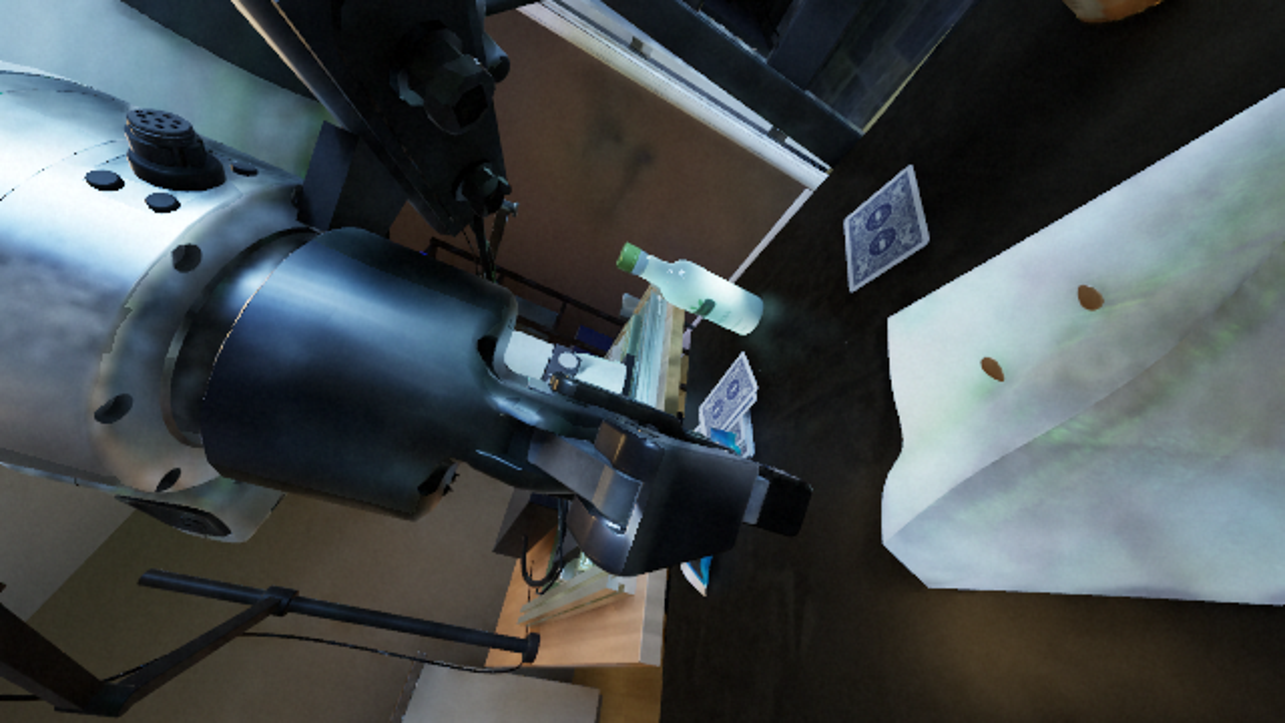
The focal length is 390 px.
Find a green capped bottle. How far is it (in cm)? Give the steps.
Location: (683, 278)
Edge pixels: (637, 261), (758, 321)
Size in pixels = √((758 − 637)² + (321 − 261)²) = 135 px
True size ≈ 14.6 cm
Depth = focal length × true size / size in pixels = 390 × 14.6 / 135 = 42.2 cm
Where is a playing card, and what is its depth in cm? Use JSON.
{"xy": [715, 410], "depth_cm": 40.9}
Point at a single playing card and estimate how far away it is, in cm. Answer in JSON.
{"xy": [900, 209], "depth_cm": 29.0}
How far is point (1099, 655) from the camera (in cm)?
13.0
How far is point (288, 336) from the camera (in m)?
0.081
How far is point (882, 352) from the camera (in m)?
0.258
